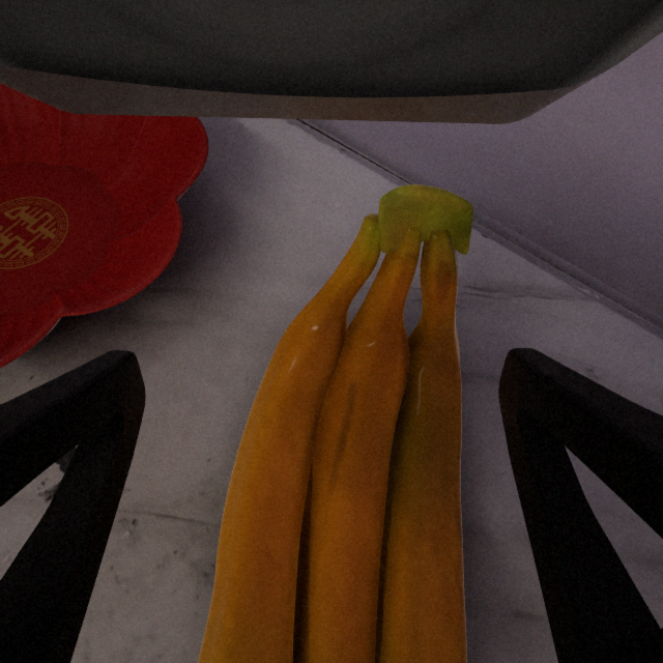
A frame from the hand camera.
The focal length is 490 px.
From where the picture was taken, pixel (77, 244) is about 12 inches away.
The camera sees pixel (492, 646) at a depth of 9 inches.
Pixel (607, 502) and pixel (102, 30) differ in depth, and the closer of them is pixel (102, 30).
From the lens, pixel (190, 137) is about 12 inches away.
